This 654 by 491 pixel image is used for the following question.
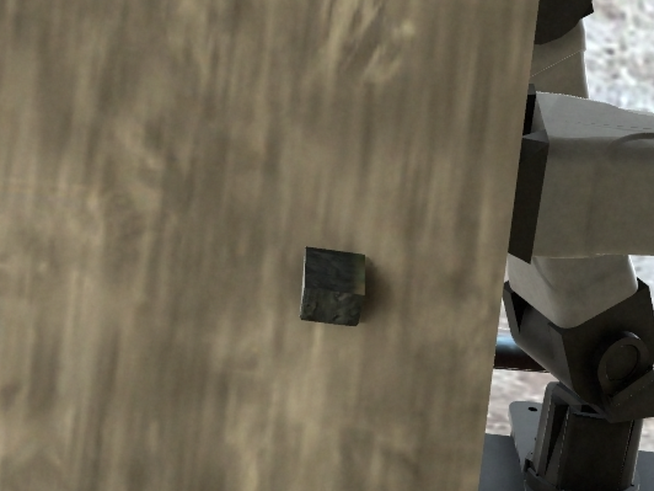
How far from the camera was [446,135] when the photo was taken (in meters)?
1.490

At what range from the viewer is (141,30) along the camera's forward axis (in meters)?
1.477

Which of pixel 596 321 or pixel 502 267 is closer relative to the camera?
pixel 502 267

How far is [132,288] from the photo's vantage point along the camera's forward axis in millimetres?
1483

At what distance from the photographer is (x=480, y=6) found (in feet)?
4.880

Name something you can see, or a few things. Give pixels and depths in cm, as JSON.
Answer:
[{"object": "dark bar", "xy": [333, 284], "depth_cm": 147.8}]

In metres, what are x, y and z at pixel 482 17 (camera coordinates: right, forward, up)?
(0.061, 1.488, 0.090)

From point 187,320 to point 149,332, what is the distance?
0.62 inches

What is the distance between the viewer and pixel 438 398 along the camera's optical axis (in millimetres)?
1497

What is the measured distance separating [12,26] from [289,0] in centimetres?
10.9

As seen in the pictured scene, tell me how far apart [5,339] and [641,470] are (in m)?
0.900

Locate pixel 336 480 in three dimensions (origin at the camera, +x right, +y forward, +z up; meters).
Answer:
(0.004, 1.495, -0.093)

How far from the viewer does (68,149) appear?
147.8cm

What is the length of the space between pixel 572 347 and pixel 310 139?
2.320 feet

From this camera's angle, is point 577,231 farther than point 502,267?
Yes

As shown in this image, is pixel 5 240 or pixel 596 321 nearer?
pixel 5 240

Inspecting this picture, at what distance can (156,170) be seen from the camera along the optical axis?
1481mm

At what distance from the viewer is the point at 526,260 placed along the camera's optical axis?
1.613m
